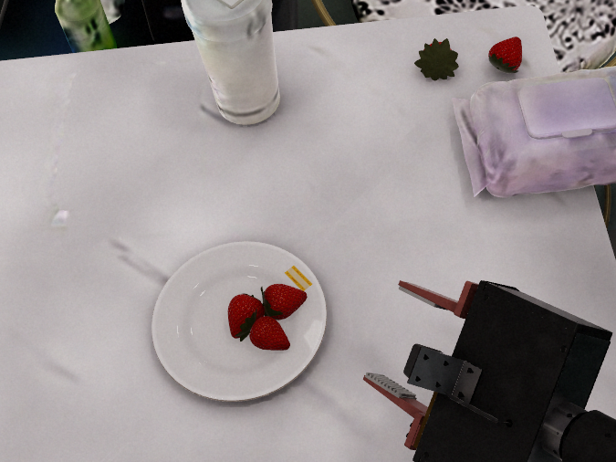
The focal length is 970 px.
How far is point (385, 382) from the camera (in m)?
0.75
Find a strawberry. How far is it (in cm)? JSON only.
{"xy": [504, 57], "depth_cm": 98.9}
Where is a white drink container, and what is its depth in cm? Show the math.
Pixel: (251, 61)
Edge pixels: (209, 80), (276, 66)
Size in pixels = sqrt((276 - 209)^2 + (80 - 66)^2) = 68 px
Actual size: about 6.8 cm
Depth = focal length * actual size / size in pixels = 970 * 6.8 / 68 = 97.0 cm
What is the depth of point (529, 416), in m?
0.63
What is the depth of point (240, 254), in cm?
90.4
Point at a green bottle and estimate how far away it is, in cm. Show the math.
Pixel: (90, 32)
Edge pixels: (62, 27), (104, 11)
Size in pixels = sqrt((104 - 62)^2 + (27 - 11)^2) = 45 px
Actual size: about 6.2 cm
Depth = focal length * actual size / size in pixels = 970 * 6.2 / 45 = 133.6 cm
